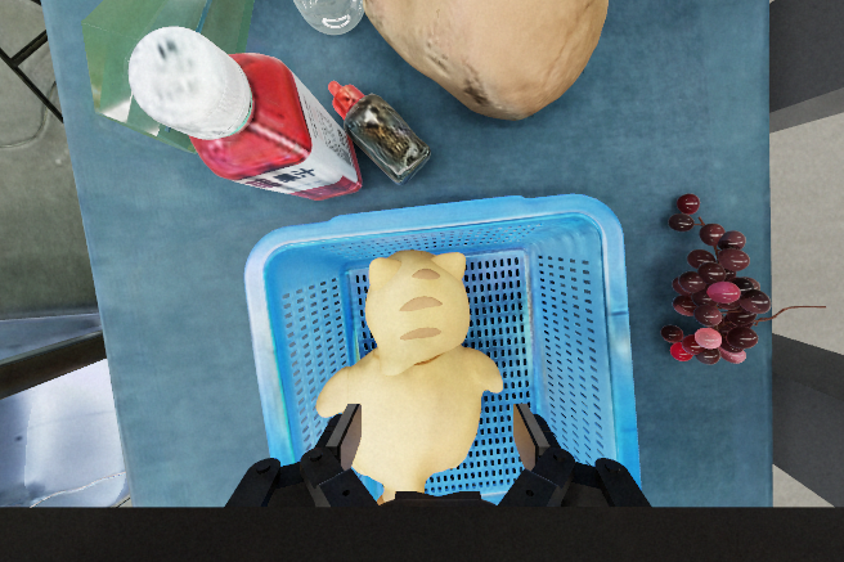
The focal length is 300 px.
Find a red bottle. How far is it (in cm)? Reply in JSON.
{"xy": [282, 138], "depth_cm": 15.7}
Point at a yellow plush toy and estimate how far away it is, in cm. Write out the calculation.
Position in the image: (417, 423)
Endpoints: (369, 264), (433, 473)
Apparent size = √((433 − 369)² + (473 − 264)²) = 219 px
Physical size ≈ 17.2 cm
Distance = focal length × physical size / apparent size = 300 × 17.2 / 219 = 23.6 cm
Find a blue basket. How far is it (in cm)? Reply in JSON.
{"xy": [287, 261], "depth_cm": 22.6}
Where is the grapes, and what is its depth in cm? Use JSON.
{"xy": [717, 284], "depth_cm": 25.3}
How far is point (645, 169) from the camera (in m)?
0.308
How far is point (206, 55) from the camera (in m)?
0.121
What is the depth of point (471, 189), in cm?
30.8
